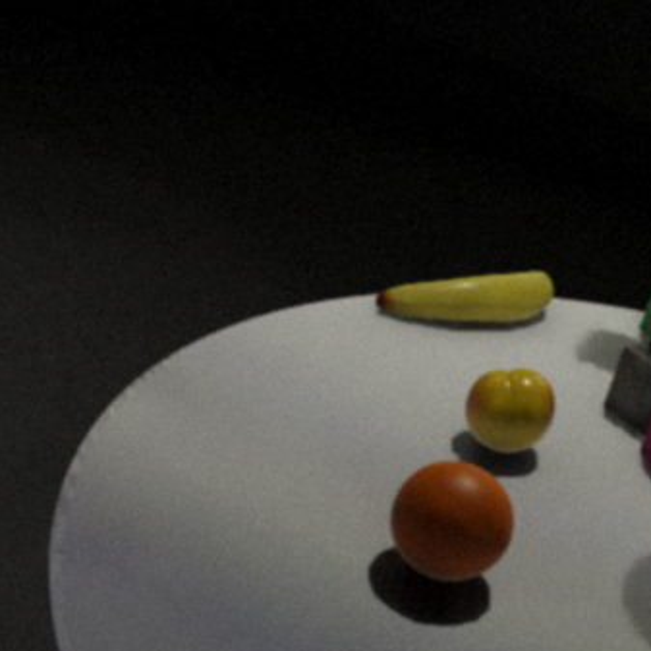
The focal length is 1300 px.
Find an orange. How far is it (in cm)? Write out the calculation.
Pixel: (451, 503)
Opposite edges: (390, 521), (513, 521)
Span in pixels = 513 - 390 = 123 px
Physical span ≈ 7.1 cm
Distance from the camera = focal length × physical span / span in pixels = 1300 × 7.1 / 123 = 75.0 cm
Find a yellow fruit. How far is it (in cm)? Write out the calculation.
Pixel: (516, 398)
Opposite edges: (466, 410), (554, 410)
Span in pixels = 554 - 466 = 88 px
Physical span ≈ 6.1 cm
Distance from the camera = focal length × physical span / span in pixels = 1300 × 6.1 / 88 = 90.1 cm
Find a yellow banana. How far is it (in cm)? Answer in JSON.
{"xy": [526, 296], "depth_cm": 111.9}
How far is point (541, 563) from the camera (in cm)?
82.1
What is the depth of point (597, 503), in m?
0.897
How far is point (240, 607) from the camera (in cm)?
72.8
